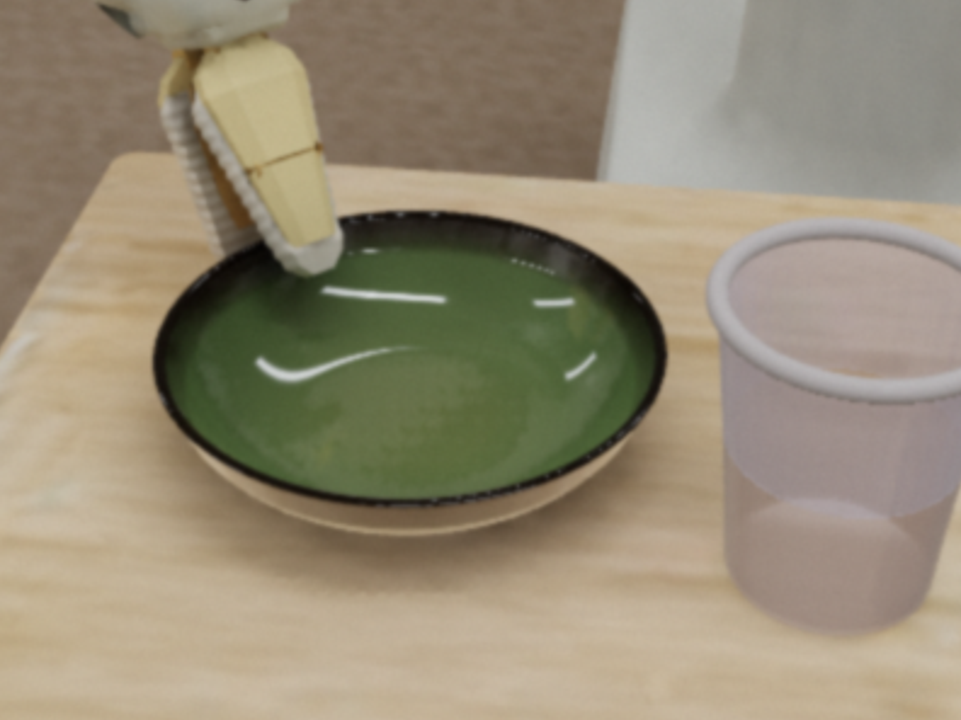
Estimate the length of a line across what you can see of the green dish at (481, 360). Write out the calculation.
Real span ≈ 19.5 cm
Opposite edges: (153, 373), (664, 373)
Span in pixels = 664 − 153 = 511 px
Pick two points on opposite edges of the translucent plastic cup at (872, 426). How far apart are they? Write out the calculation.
Real span ≈ 14.5 cm
Opposite edges: (858, 218), (886, 630)
Span in pixels = √((886 − 858)² + (630 − 218)²) = 413 px
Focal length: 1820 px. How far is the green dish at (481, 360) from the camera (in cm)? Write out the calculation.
Depth = focal length × real span / span in pixels = 1820 × 19.5 / 511 = 69.5 cm
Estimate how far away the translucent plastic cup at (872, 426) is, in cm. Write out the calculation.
Depth = focal length × real span / span in pixels = 1820 × 14.5 / 413 = 63.9 cm
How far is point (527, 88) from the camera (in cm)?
196.5
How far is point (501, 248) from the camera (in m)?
0.793
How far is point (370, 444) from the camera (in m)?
0.714
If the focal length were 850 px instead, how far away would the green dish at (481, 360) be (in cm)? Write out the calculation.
Depth = focal length × real span / span in pixels = 850 × 19.5 / 511 = 32.4 cm
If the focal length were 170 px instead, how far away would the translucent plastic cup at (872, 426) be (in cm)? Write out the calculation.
Depth = focal length × real span / span in pixels = 170 × 14.5 / 413 = 6.0 cm
